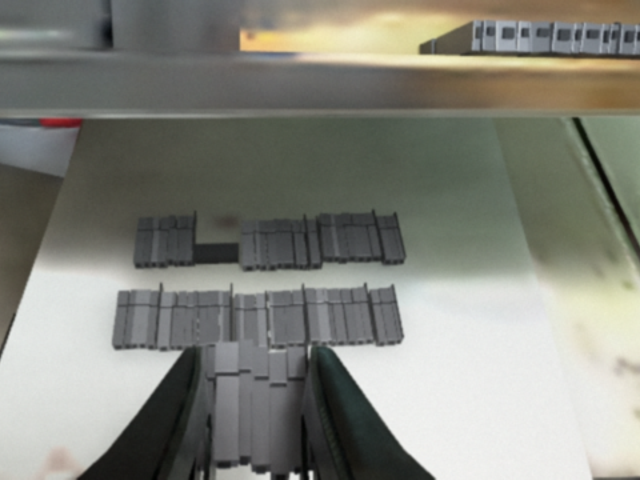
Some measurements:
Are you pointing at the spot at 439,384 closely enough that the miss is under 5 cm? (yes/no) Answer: no
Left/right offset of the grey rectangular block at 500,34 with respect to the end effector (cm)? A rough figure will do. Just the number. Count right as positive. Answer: 5
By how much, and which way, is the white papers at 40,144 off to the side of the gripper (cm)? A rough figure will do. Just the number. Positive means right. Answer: -16
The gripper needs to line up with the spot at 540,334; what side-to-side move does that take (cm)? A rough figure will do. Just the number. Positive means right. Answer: 11
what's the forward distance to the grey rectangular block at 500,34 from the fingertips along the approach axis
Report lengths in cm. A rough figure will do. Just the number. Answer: 3
